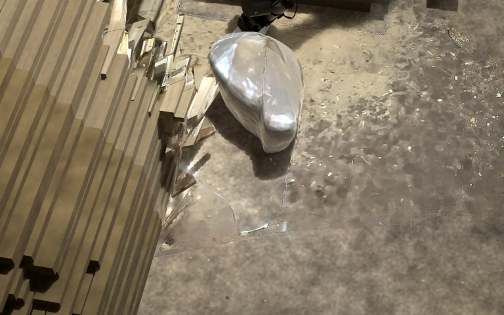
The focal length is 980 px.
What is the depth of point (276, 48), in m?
2.385
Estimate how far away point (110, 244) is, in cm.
200.9
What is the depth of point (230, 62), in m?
2.369
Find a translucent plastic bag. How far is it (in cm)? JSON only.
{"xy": [247, 85], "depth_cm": 233.6}
